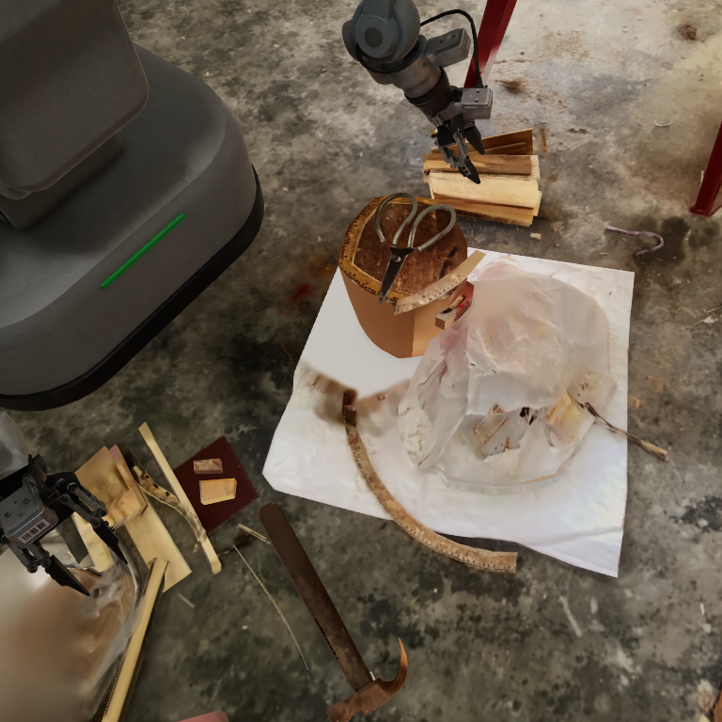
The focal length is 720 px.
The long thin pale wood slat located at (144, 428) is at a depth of 112.5 cm.
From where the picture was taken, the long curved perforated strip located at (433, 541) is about 101.1 cm away.
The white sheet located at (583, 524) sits 101.1 cm from the camera.
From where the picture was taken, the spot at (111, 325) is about 105.4 cm away.
